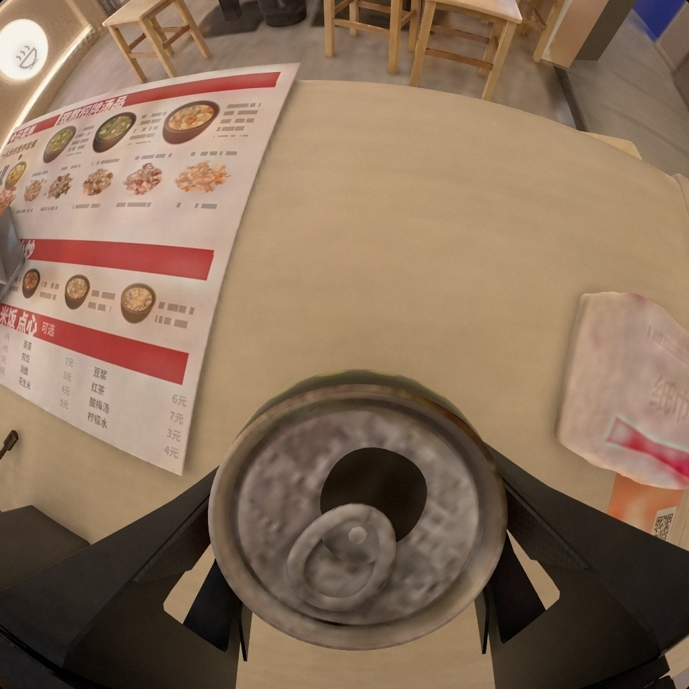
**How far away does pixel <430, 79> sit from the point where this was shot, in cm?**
103.2 cm

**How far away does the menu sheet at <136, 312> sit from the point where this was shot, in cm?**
17.8 cm

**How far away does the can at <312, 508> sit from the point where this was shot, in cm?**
5.6 cm

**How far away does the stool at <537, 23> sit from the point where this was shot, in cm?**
82.1 cm

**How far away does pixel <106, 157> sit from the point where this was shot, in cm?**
19.7 cm

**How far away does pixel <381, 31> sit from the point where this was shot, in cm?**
85.4 cm

